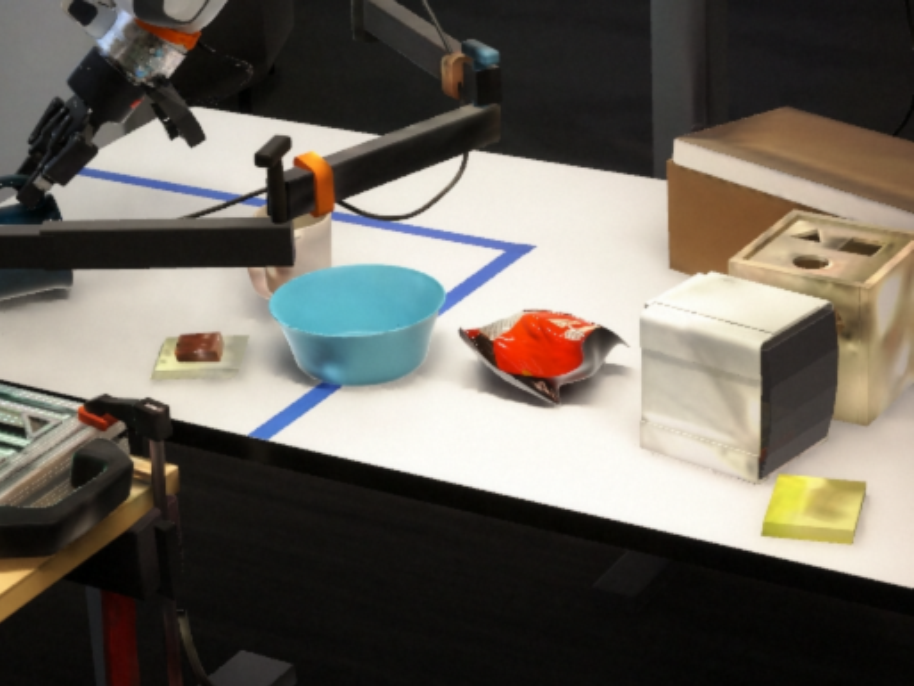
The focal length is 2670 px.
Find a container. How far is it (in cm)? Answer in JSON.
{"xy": [734, 375], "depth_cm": 233.1}
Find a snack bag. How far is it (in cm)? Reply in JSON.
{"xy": [551, 343], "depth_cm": 250.4}
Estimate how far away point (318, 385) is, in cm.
260.0
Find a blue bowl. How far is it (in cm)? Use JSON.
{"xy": [362, 305], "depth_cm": 269.7}
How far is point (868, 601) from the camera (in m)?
2.21
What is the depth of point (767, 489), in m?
2.35
